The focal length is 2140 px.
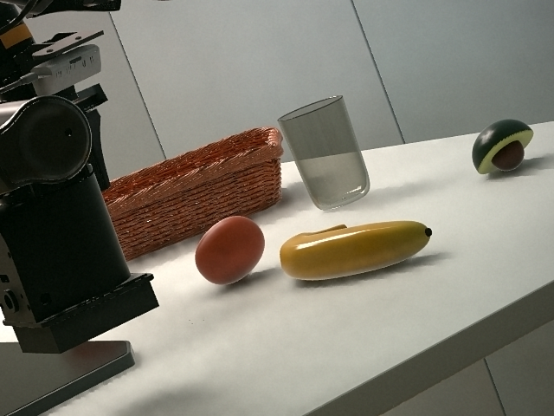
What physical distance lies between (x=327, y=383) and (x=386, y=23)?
1118 mm

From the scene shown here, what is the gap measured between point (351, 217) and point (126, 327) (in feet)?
0.825

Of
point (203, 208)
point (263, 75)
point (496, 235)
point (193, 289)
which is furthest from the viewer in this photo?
point (263, 75)

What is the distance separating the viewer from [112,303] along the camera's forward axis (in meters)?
1.541

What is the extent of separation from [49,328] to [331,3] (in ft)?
3.503

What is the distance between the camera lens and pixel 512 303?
4.659ft

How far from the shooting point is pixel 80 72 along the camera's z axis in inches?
75.53

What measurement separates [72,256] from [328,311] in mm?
207

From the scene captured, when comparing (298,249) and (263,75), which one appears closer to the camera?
(298,249)

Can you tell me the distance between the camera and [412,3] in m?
2.412

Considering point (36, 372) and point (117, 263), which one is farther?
point (36, 372)

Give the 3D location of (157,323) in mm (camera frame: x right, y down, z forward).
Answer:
(-103, 99, 1829)

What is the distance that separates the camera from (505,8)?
2306 millimetres

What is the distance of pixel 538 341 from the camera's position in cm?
246.8

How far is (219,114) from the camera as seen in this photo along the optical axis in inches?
106.09

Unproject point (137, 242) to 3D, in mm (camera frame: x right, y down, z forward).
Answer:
(-145, 35, 2215)

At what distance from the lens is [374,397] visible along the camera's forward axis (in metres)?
1.360
